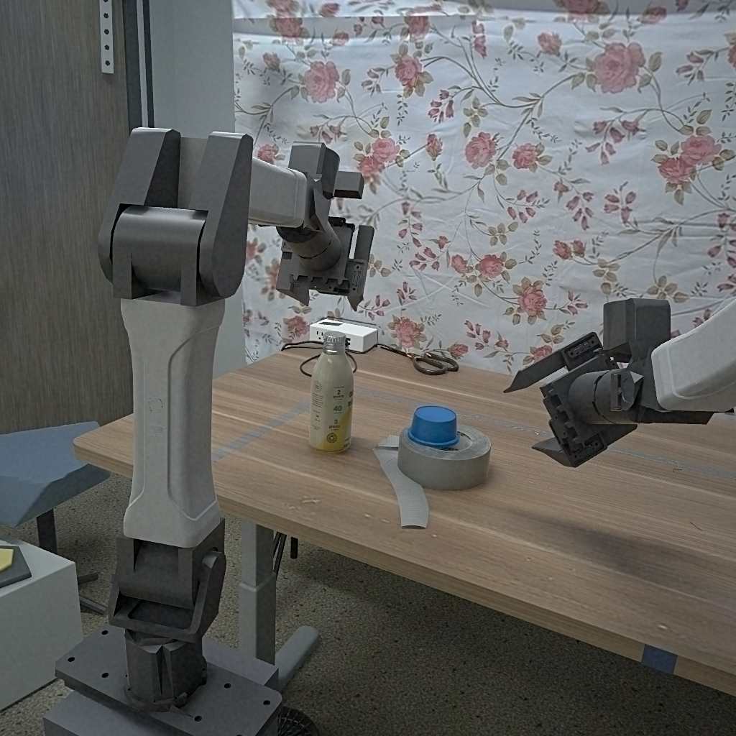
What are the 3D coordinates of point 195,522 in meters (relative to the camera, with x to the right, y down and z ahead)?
(-0.136, 0.123, 0.548)

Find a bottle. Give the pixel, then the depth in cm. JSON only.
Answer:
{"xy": [331, 370], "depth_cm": 102.2}

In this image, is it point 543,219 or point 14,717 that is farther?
point 14,717

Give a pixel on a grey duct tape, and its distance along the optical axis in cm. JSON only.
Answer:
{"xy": [468, 458], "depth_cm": 96.1}

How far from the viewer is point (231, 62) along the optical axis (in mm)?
2473

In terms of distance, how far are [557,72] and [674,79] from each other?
0.199 metres

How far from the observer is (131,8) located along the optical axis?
2.405 metres

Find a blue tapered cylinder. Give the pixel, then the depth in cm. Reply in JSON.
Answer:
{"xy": [430, 427], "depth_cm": 98.9}

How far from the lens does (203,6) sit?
97.14 inches

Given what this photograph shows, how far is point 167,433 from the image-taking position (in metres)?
0.527

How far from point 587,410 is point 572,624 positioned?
0.742ft

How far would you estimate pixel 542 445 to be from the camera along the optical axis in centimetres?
84.4

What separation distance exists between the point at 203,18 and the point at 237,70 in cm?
114.3

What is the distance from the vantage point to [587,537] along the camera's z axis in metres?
0.876

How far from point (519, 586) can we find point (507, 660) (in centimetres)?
123.8

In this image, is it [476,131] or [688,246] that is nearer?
[688,246]

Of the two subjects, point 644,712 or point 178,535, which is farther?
point 644,712

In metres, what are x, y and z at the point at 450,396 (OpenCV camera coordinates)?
(0.157, 0.054, 1.323)

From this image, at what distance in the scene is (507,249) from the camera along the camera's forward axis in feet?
4.603

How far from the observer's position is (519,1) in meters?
1.247

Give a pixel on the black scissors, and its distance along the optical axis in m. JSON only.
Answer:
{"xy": [429, 361], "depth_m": 1.494}
